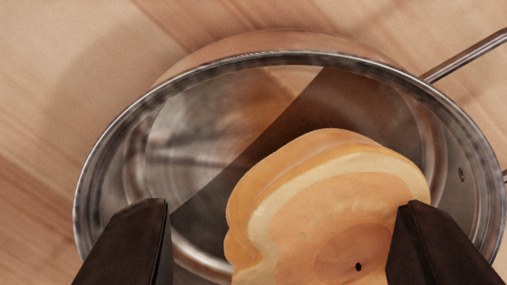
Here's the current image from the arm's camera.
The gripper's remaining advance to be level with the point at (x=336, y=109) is 25 mm.
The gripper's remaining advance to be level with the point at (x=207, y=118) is 24 mm.
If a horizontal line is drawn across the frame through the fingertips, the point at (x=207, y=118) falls above it.
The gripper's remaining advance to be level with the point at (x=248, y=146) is 25 mm.
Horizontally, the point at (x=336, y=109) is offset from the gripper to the right.
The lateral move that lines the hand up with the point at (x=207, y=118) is 19 mm to the left.
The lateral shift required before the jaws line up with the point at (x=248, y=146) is 8 mm to the left.
